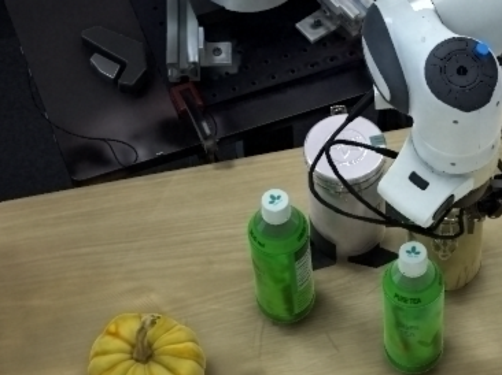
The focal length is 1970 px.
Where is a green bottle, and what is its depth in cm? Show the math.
Location: (421, 348)
Opposite edges: (384, 315), (443, 315)
Size in pixels = 443 − 384 = 59 px
Physical size ≈ 6.4 cm
Distance from the camera = focal length × physical size / size in pixels = 1970 × 6.4 / 59 = 213.7 cm
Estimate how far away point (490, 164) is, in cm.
192.9
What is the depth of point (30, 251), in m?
2.30
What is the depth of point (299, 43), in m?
2.44
